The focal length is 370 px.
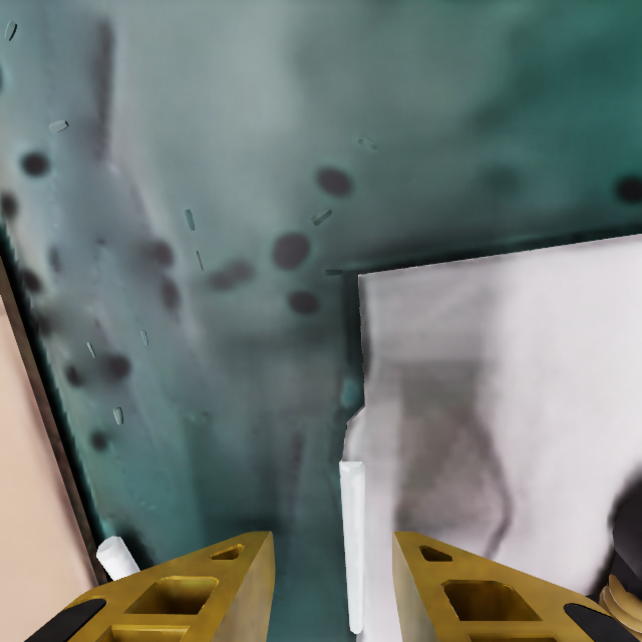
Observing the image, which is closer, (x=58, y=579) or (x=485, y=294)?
(x=485, y=294)

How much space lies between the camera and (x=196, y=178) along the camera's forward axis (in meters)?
0.07

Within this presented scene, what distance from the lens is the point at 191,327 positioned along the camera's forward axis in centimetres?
8.0

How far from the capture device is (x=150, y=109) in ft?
0.23

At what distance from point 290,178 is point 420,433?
60 millimetres

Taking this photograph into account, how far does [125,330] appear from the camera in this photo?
8.1 cm

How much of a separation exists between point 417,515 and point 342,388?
0.04m

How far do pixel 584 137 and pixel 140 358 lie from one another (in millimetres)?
98

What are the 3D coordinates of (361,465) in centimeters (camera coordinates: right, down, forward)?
(0.9, 3.2, 8.2)

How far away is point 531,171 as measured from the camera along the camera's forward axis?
70mm

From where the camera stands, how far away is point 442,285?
0.07 m

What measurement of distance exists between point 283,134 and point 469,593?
86 mm

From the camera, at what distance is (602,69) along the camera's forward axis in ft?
0.21

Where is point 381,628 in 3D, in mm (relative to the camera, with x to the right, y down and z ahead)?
(16, 80, 97)

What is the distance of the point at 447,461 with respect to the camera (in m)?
0.08

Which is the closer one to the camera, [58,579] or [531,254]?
[531,254]

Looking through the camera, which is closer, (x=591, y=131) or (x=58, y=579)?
(x=591, y=131)
